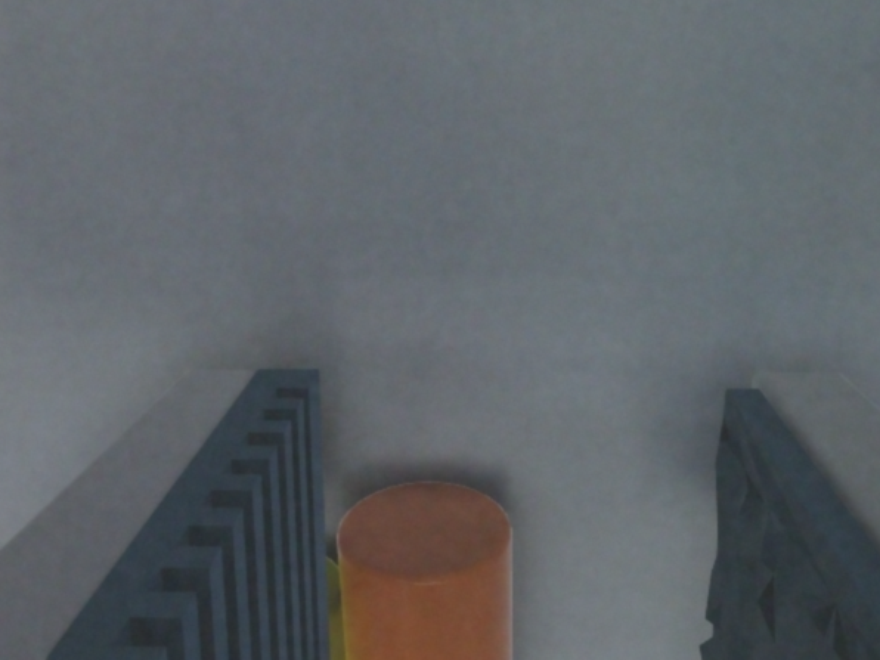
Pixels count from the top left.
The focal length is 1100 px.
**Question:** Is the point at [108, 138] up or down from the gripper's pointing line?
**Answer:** up

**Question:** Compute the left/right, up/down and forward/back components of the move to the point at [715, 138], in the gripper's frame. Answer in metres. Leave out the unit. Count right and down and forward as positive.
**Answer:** (+0.016, -0.026, +0.017)

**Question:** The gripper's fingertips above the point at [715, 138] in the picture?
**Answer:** no

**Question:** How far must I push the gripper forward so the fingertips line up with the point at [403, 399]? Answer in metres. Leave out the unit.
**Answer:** 0.020

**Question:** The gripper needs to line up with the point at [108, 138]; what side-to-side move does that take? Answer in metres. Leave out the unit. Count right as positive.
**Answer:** -0.031

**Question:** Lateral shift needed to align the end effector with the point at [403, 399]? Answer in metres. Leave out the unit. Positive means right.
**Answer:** -0.009

